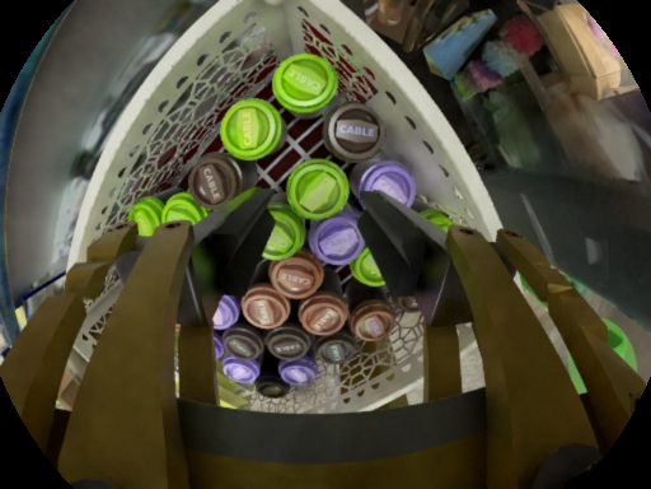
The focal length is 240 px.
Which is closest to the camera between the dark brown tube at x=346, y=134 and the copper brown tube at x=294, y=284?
The dark brown tube.

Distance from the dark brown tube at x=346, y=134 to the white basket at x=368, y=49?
8.0 cm.

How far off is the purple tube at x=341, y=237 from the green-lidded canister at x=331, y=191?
4.0 cm.

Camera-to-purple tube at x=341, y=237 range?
20.2 cm.

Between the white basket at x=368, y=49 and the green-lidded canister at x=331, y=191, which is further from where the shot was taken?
The green-lidded canister.

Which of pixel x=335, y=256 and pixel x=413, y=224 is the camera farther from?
Pixel x=335, y=256.

